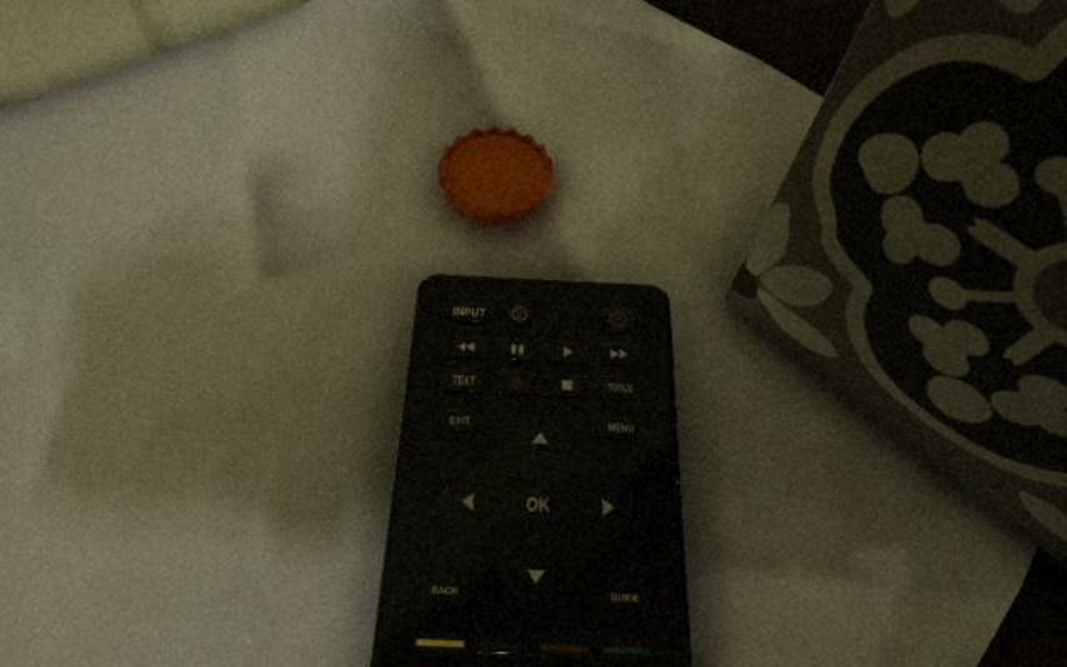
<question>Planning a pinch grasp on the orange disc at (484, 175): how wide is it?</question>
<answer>3.2 cm</answer>
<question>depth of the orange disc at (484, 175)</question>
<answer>20.7 cm</answer>
